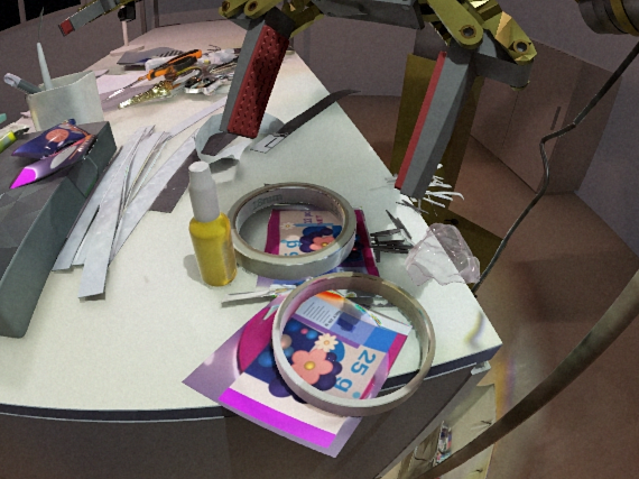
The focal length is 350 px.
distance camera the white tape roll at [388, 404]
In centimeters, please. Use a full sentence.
The estimated depth of the white tape roll at [388, 404] from the camera is 14.4 centimeters.
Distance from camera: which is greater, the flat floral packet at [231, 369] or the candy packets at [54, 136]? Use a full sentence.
Depth comparison of the flat floral packet at [231, 369] and the candy packets at [54, 136]: the farther is the candy packets.
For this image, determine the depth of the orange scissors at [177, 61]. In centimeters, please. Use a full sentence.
The orange scissors at [177, 61] appears at a camera distance of 52.2 centimeters.
